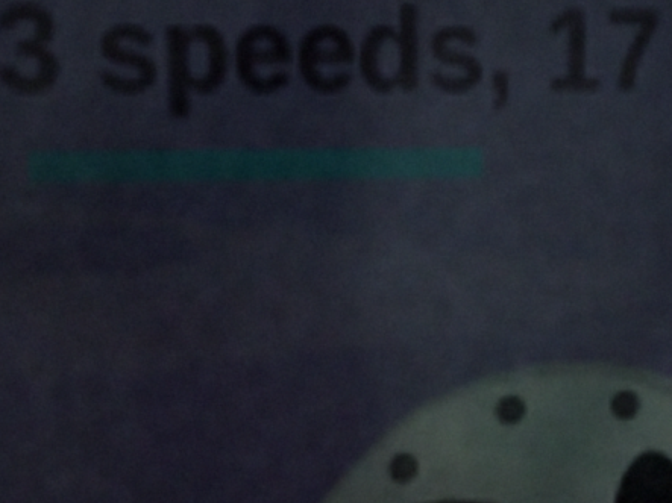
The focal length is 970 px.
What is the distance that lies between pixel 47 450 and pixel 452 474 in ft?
0.100

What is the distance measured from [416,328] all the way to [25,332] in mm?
29

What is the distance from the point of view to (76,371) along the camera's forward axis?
71 millimetres

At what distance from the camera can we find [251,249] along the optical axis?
72mm

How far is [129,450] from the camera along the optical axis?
0.072 metres

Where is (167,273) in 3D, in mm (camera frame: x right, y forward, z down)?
(-12, 71, 2)

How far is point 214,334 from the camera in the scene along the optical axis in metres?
0.072

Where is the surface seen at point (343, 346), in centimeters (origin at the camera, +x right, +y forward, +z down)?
(0.1, 7.3, 0.7)

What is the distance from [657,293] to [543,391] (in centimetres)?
1.2

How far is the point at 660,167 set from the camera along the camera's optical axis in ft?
0.245

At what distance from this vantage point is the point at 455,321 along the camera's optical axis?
0.074 meters

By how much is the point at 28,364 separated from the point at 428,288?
0.098 feet

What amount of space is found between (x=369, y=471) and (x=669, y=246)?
0.029m

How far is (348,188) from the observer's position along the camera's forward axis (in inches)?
2.84

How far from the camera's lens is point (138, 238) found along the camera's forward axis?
0.232ft

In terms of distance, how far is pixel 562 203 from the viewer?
74 mm

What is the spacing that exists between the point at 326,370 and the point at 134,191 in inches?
0.76

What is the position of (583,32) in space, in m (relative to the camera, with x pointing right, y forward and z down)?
(0.019, 0.073, -0.016)
